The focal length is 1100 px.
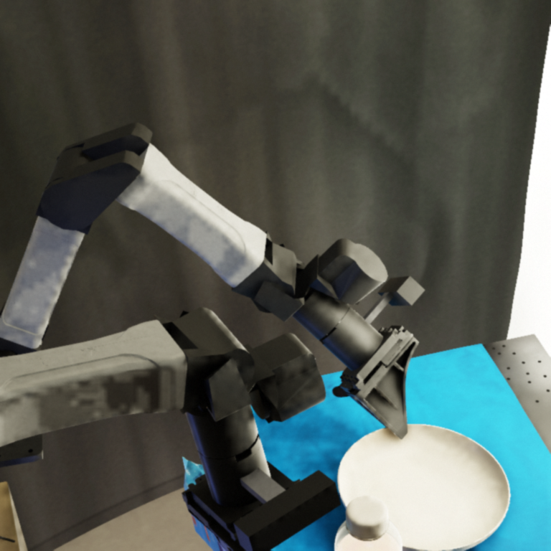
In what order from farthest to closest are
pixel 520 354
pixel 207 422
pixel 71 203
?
pixel 520 354 → pixel 71 203 → pixel 207 422

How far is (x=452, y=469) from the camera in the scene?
1316 mm

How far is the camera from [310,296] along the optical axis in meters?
1.30

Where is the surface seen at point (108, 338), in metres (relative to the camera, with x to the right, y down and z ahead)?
(-0.135, 0.051, 0.886)

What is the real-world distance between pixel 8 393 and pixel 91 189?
42.2 centimetres

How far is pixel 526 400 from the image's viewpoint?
4.637 ft

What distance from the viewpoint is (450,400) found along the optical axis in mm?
1418

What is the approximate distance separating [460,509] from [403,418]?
0.430 ft

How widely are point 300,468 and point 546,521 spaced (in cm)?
29.5

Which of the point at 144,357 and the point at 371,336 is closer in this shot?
the point at 144,357

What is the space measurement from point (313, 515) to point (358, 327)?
0.41 m

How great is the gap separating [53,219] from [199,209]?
163 millimetres

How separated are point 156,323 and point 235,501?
18.9cm

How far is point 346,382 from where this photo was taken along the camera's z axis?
52.59 inches

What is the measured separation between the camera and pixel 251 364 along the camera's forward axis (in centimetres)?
91.2

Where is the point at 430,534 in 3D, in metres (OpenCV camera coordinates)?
(0.174, 0.292, 1.234)

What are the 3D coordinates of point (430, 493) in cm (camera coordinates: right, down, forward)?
(18.1, 25.5, 128.5)

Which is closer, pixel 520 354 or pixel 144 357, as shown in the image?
pixel 144 357

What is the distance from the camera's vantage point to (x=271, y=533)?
913mm

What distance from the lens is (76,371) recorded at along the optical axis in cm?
84.3

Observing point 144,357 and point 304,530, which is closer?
point 144,357

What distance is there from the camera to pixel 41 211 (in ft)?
4.03

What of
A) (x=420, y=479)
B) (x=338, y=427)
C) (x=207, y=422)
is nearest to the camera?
(x=207, y=422)
